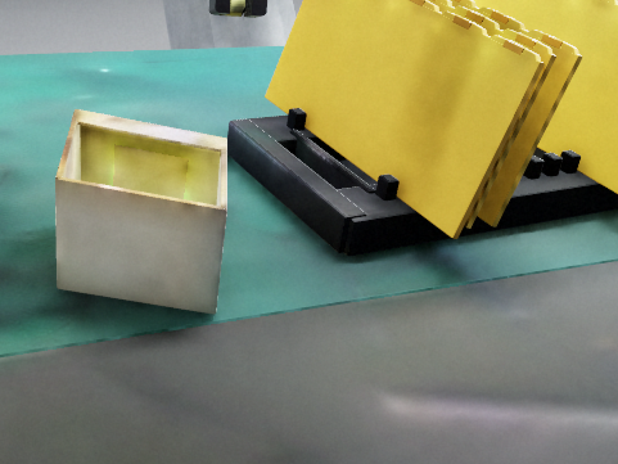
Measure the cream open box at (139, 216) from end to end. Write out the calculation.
Physical size ~ 9.8 cm
Edge pixels: (126, 300), (155, 124)
Apparent size = sqrt((155 - 126)**2 + (300 - 124)**2) = 178 px
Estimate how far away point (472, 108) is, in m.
0.55
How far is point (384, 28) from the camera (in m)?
0.61
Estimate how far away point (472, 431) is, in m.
0.45
